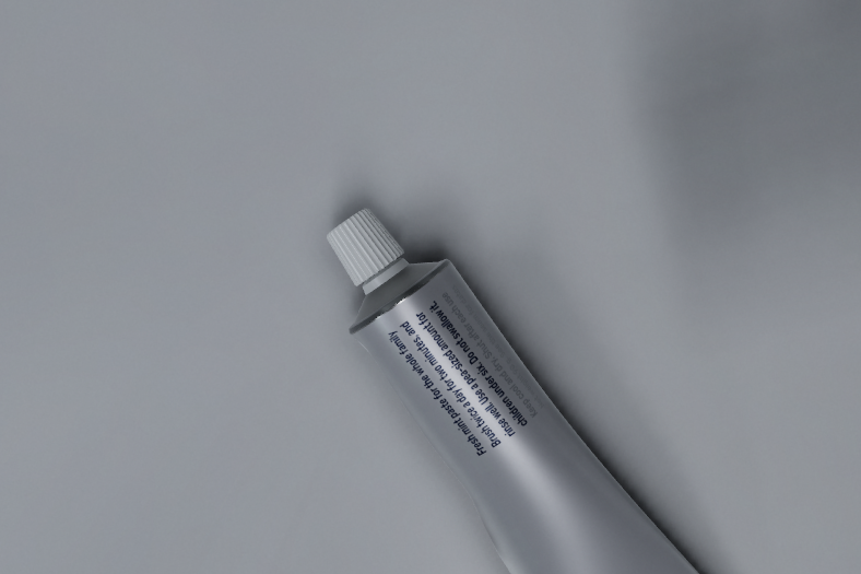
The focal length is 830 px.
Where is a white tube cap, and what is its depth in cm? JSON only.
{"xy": [369, 237], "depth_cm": 22.0}
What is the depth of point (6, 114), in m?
0.253
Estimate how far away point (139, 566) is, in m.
0.242
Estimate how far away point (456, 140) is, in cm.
24.9
